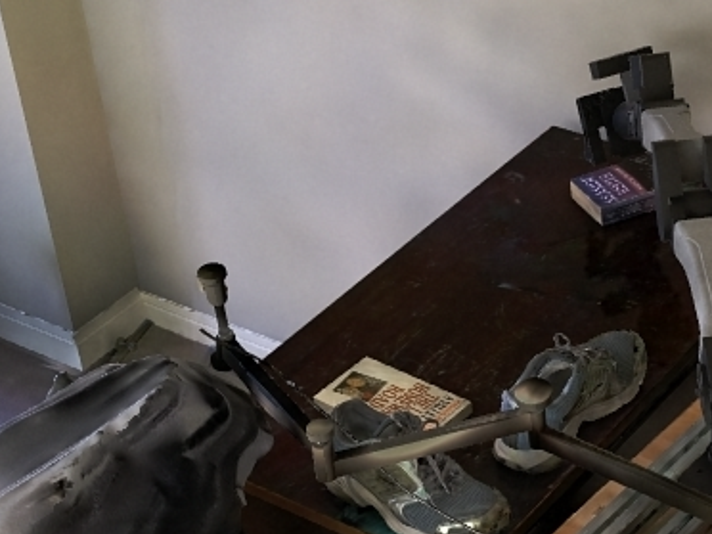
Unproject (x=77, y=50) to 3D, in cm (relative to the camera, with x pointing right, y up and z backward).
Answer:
(-53.1, 41.3, -370.7)

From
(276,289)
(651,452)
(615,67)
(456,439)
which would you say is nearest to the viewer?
(456,439)

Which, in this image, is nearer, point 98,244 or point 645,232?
point 645,232

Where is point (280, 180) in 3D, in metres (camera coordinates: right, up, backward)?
(-0.140, 0.159, -3.578)

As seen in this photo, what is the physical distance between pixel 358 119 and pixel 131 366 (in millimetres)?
1294

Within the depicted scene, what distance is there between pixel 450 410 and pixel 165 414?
1.615 ft

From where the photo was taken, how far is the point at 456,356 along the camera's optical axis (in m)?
2.553

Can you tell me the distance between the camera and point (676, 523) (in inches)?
86.55

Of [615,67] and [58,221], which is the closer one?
[615,67]

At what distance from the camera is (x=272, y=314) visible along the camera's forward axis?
3800mm

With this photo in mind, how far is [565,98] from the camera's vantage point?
3.034 metres

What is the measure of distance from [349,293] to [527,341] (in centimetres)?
28.2

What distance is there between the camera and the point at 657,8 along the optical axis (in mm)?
2831

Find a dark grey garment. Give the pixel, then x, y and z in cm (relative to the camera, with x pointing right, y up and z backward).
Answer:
[144, 458], at (-22.2, -20.1, -204.5)

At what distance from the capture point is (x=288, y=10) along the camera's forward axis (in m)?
3.334

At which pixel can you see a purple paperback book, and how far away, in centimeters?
(619, 188), 280.1 centimeters

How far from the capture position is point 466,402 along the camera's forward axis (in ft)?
8.010

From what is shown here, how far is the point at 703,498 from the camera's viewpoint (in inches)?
75.38

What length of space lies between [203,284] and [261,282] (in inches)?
64.99
